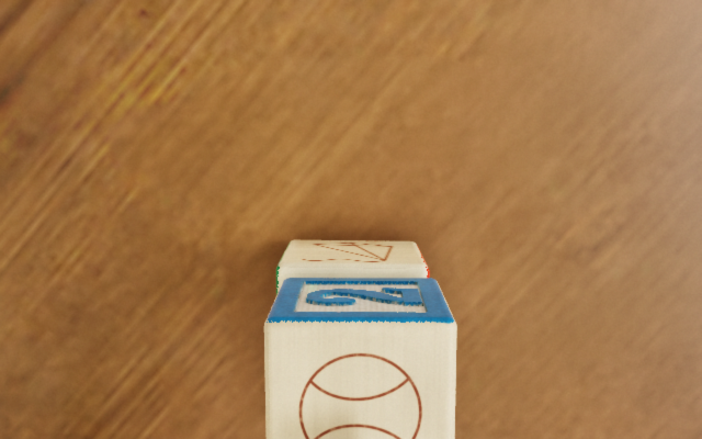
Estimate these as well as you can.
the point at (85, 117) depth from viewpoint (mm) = 175
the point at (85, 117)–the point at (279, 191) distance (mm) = 48
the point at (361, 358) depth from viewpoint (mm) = 118
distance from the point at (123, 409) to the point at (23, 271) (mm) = 41
